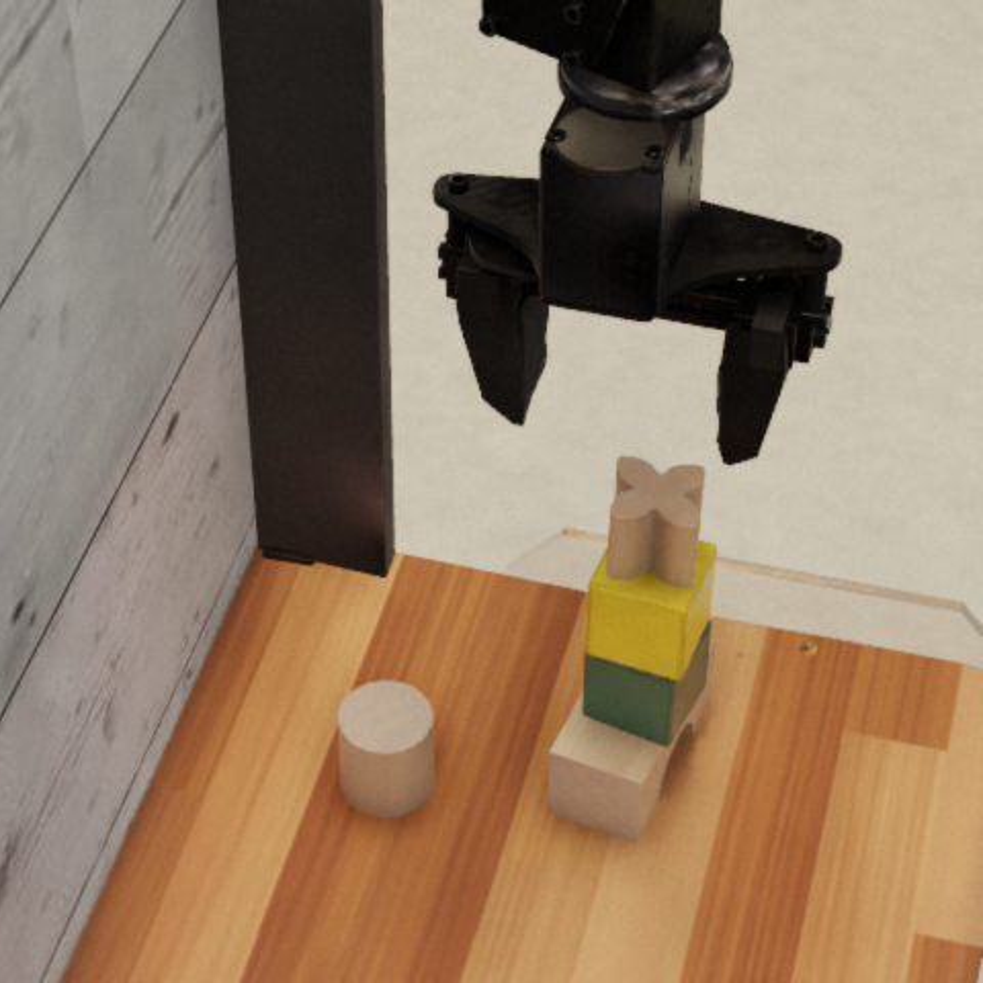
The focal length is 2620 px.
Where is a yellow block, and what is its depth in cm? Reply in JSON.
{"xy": [617, 629], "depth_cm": 72.9}
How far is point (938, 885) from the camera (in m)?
0.754
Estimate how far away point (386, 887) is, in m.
0.760
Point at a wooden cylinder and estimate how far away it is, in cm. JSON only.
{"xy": [379, 744], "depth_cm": 75.9}
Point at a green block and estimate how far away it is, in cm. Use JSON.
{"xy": [619, 703], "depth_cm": 75.2}
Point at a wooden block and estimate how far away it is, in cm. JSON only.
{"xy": [650, 506], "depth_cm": 70.6}
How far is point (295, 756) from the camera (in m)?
0.796
